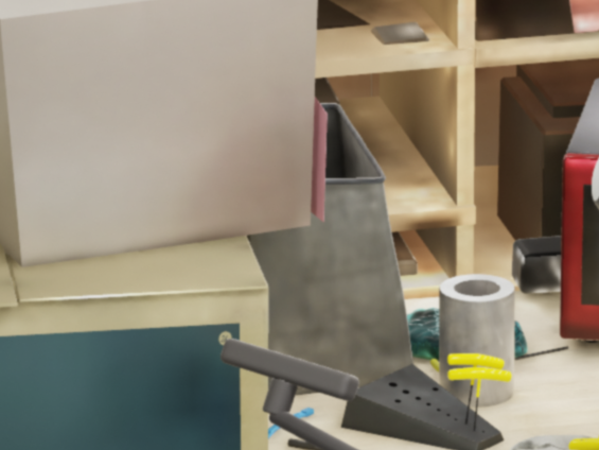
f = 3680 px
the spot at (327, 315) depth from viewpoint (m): 4.91
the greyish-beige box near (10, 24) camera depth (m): 4.34
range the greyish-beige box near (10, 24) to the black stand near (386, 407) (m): 0.80
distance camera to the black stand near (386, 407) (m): 4.80
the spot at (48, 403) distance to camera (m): 4.41
